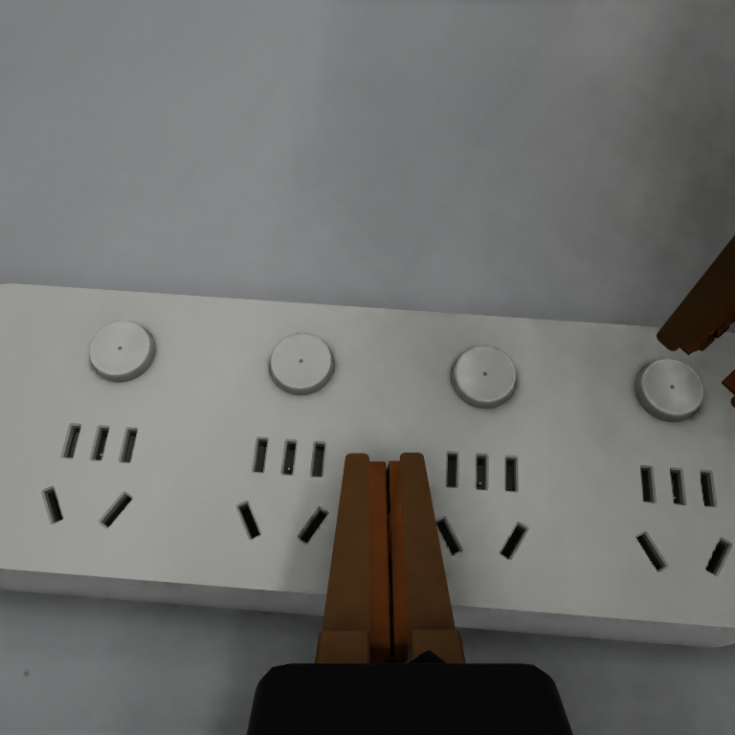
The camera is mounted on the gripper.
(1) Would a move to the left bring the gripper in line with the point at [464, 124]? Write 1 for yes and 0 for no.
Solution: 0
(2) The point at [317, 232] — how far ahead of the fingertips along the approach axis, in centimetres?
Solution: ~10.2 centimetres
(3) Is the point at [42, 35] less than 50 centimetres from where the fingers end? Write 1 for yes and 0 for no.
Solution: 1
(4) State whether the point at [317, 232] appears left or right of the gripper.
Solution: left
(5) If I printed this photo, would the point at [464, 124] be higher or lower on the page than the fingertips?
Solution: higher
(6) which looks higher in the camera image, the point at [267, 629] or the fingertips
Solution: the fingertips
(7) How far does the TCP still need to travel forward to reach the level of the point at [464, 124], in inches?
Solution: ~5.6 inches
